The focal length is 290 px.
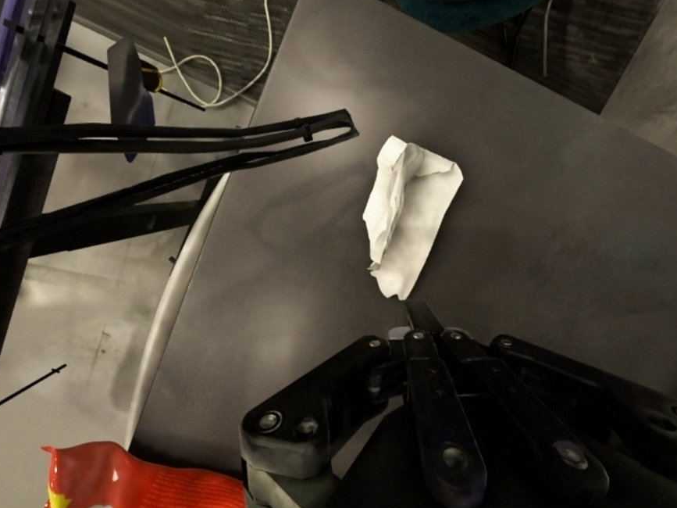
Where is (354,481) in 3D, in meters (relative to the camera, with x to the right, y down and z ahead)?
(0.004, 0.048, 0.064)

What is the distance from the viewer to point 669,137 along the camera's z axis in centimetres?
65.5

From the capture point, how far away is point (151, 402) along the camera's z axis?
0.30 m

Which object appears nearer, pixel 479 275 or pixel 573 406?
pixel 573 406

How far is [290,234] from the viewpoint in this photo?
25.1 centimetres

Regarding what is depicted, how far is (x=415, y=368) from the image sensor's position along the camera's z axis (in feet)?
0.29

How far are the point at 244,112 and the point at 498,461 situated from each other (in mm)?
1195

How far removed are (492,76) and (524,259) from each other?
15.2 cm

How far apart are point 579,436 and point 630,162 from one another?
0.850 ft

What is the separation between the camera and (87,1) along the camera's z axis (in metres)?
1.01

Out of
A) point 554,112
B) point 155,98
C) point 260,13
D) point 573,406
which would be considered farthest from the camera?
point 155,98

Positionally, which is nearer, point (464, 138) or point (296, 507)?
point (296, 507)

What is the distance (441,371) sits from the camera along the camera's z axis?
0.09 m

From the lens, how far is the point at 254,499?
7.7 cm

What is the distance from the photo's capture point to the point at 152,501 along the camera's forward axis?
0.900 feet

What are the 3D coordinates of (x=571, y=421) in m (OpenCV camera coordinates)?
(0.079, 0.056, 0.093)

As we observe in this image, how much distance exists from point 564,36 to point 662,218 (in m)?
1.11

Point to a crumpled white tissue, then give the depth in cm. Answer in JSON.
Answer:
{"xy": [397, 237], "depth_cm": 22.9}
